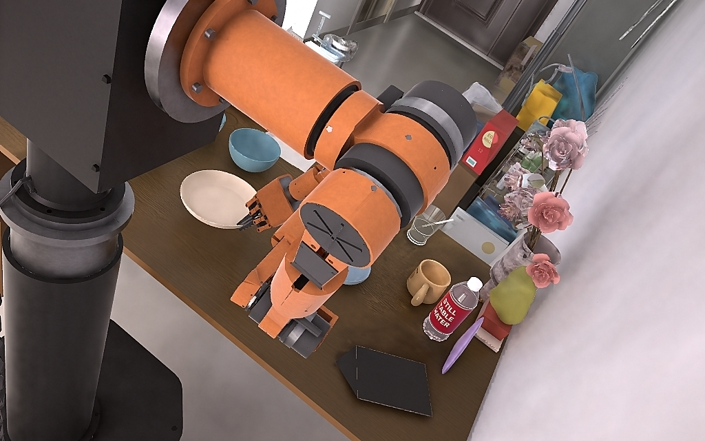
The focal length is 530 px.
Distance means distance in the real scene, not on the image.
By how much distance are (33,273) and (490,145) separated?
2.273m

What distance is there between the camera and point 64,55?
0.458m

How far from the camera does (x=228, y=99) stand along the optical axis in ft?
1.532

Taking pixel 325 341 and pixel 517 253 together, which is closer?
pixel 325 341

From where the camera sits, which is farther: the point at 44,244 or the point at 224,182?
the point at 224,182

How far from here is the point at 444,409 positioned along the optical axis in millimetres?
1145

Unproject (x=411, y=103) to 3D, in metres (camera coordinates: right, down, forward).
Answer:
(0.050, -0.098, 0.443)

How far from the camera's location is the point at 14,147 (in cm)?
117.8

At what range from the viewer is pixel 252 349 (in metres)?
1.058

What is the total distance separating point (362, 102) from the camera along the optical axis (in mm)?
432

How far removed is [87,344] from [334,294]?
552mm

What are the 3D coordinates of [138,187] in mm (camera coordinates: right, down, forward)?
(-506, -79, 1242)

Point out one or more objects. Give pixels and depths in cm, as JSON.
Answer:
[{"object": "flower vase", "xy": [568, 150], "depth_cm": 117.4}, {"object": "blue bowl", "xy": [263, 154], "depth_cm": 149.3}, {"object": "purple rounded slab", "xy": [456, 355], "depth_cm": 120.8}, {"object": "black flat case", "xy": [396, 375], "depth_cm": 114.0}, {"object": "white booklet", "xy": [486, 339], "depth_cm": 133.9}, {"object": "water bottle", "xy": [460, 292], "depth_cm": 118.7}]

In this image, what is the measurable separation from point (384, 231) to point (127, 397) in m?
1.076

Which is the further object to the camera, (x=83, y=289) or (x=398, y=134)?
(x=83, y=289)

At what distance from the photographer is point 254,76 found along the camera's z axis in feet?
1.430

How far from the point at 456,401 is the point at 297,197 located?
58.0cm

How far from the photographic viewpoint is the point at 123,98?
46.9 cm
